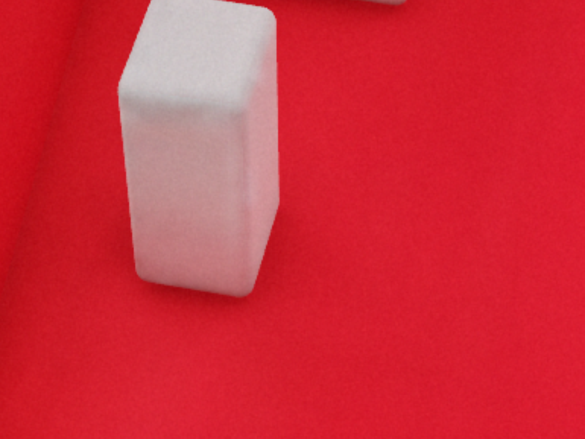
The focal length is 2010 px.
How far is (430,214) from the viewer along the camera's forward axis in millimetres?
427

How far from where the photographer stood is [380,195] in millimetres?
431

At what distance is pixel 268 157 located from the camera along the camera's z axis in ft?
1.318

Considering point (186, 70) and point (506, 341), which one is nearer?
point (186, 70)

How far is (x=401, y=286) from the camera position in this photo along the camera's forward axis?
1.358 feet

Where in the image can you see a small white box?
(184, 228)

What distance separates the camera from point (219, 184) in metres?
0.385

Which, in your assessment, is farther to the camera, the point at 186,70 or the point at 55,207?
the point at 55,207

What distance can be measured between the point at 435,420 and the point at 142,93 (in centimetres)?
8.6

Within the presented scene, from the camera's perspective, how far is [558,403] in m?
0.394

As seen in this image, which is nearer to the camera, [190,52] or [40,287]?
[190,52]

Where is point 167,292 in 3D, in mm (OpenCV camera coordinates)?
(-26, 15, 413)

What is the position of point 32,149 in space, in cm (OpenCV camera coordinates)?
(-5.6, -1.5, 43.6)

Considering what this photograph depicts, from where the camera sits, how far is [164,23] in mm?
382

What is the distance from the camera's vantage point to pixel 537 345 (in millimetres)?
403

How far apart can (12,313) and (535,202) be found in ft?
0.370

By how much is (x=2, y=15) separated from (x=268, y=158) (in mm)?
73

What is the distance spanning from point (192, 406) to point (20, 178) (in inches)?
2.71
